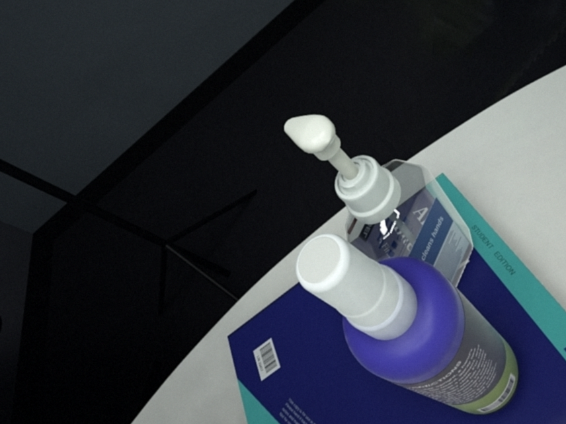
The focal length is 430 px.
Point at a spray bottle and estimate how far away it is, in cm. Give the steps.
Pixel: (472, 365)
Endpoints: (407, 388), (466, 298)
Apparent span = √((466 - 407)² + (388 - 298)²) = 108 px
True span ≈ 4.3 cm
Distance = focal length × true span / apparent span = 430 × 4.3 / 108 = 17.1 cm
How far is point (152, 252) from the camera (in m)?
1.792
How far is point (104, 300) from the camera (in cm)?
179.9
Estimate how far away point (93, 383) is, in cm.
158.0
